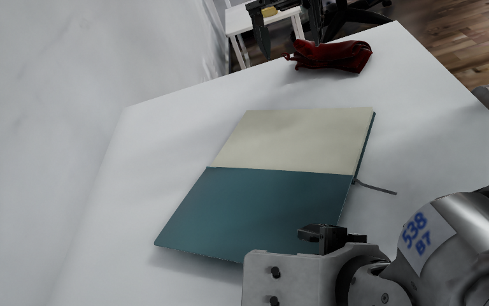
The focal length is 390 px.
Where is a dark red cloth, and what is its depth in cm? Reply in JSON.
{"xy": [361, 51], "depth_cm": 68.5}
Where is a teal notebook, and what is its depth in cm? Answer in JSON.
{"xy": [293, 149], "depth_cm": 55.5}
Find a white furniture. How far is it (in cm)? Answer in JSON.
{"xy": [242, 20], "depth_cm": 201.2}
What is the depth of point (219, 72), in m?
2.20
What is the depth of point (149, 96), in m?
1.04
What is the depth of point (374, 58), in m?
0.69
